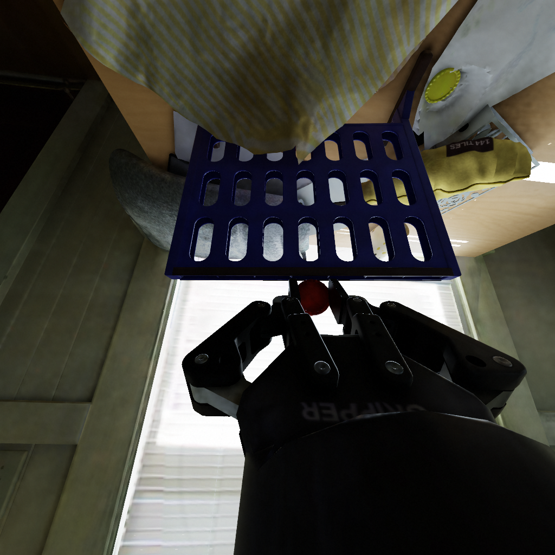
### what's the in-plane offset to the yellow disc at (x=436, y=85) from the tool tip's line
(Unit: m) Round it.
0.15 m right, 0.20 m up.

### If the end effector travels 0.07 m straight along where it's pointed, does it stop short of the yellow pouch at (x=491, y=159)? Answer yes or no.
Yes.

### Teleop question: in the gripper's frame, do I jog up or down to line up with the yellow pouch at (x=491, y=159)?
Up.

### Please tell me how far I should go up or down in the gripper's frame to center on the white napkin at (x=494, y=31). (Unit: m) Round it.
0.22 m up.

